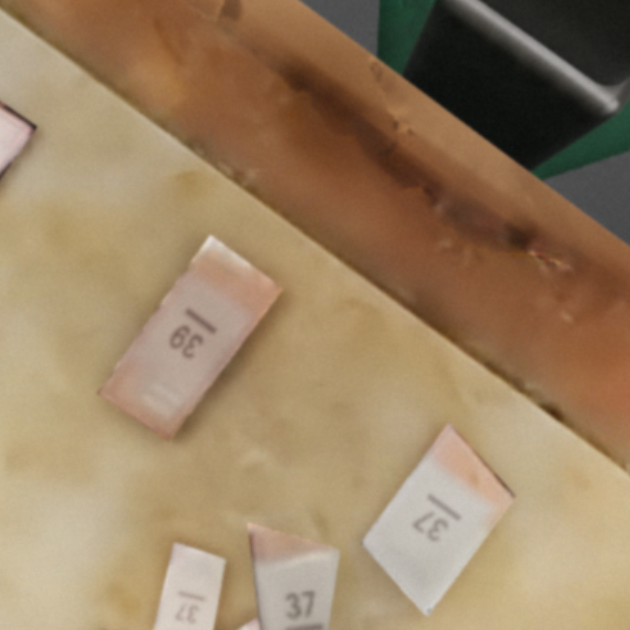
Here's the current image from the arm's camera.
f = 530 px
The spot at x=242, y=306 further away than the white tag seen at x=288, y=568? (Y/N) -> Y
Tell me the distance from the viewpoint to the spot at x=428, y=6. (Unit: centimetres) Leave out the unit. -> 93.6
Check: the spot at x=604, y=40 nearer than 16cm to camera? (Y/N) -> N
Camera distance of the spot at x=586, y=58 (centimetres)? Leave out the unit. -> 28.4
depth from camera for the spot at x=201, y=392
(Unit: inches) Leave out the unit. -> 7.2
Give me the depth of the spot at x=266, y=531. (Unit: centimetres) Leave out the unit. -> 15.4
